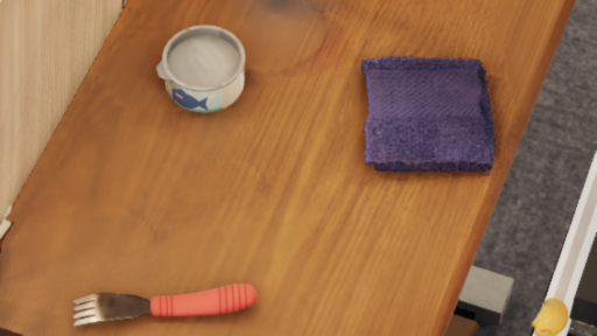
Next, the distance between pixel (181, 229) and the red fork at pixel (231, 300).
About 0.3 feet.
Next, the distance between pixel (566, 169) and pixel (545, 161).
About 0.1 feet.
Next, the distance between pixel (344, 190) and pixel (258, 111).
About 0.3 feet.
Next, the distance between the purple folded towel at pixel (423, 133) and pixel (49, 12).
About 1.0 feet.
